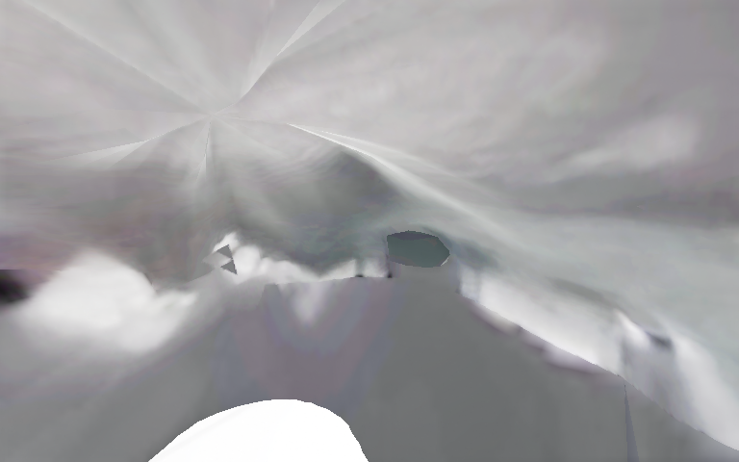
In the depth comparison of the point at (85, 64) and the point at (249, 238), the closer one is the point at (85, 64).
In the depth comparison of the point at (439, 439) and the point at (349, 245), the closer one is the point at (439, 439).
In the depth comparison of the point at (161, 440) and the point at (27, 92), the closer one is the point at (27, 92).
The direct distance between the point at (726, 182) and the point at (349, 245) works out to 294mm.
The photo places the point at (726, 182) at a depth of 78mm.
